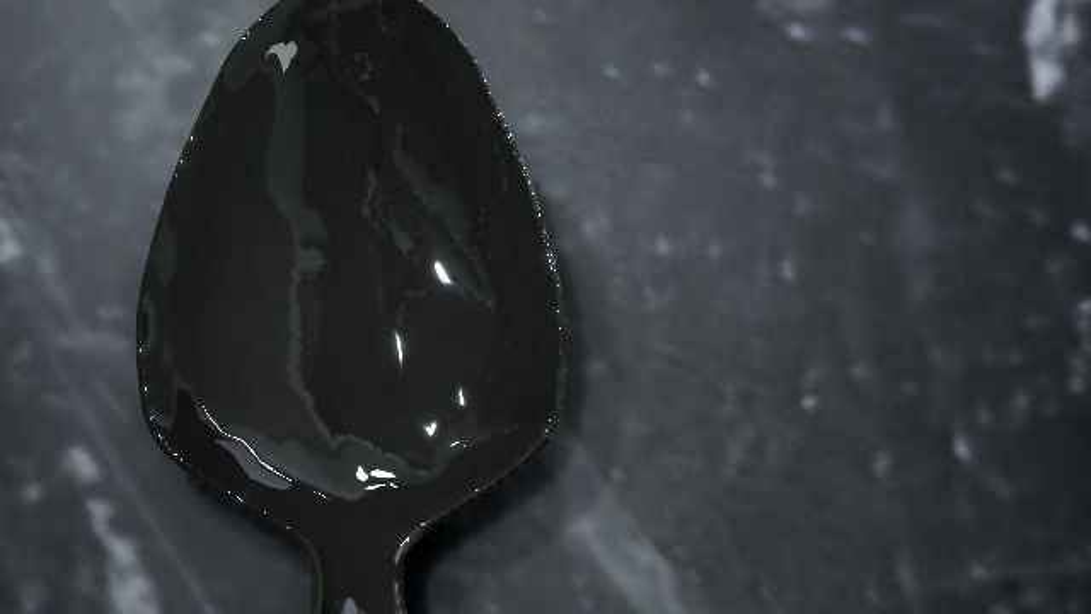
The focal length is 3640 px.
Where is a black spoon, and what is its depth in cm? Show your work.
Location: (387, 212)
Opposite edges: (138, 307), (564, 307)
Span in the image = 564 - 138 = 426 px
Physical span: about 5.7 cm
Depth = focal length * physical span / span in the image = 3640 * 5.7 / 426 = 48.7 cm
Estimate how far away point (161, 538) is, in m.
0.485
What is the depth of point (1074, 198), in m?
0.533
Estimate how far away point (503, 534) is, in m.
0.491
